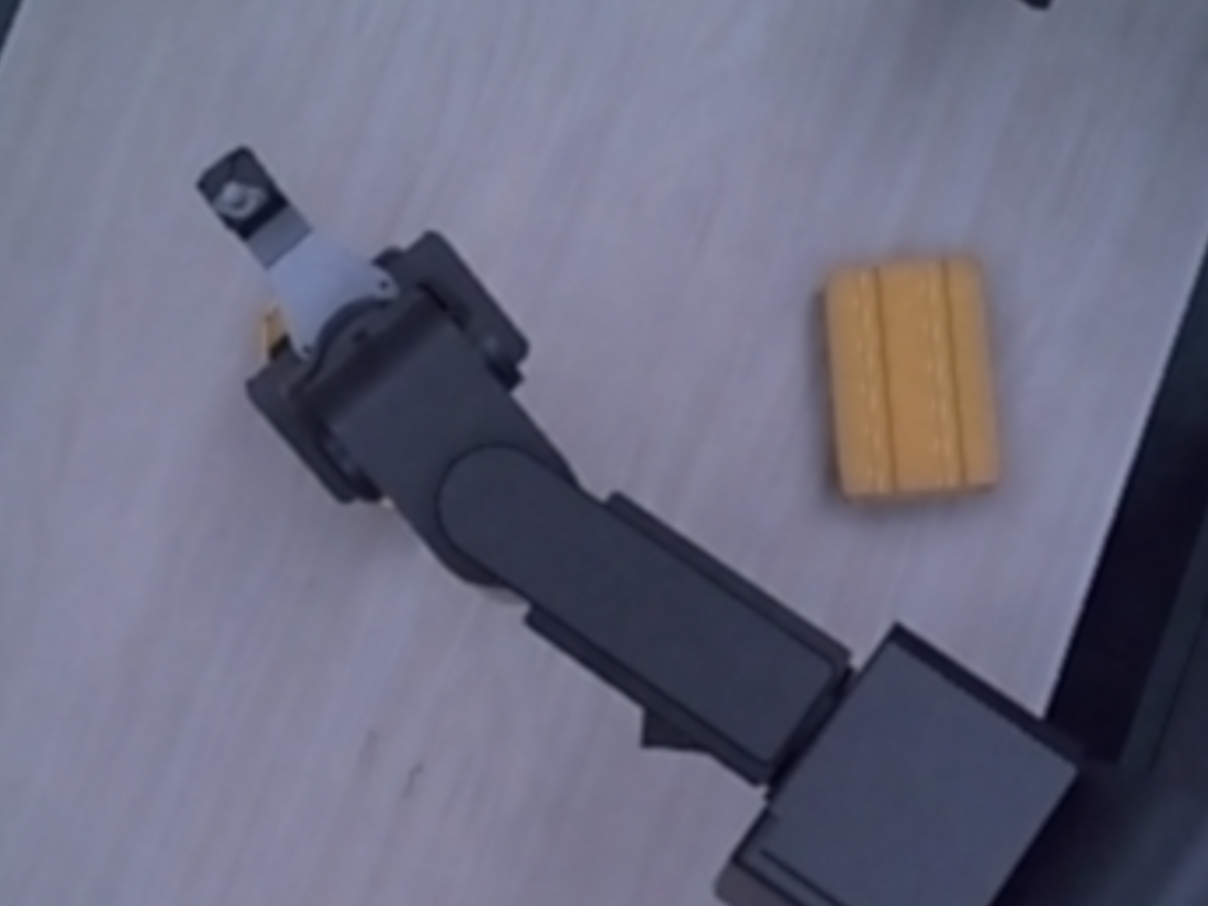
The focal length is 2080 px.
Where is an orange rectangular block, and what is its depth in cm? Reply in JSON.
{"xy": [915, 393], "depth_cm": 93.4}
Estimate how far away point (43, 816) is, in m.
1.003
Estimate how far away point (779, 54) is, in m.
0.999
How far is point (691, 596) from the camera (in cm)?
70.1
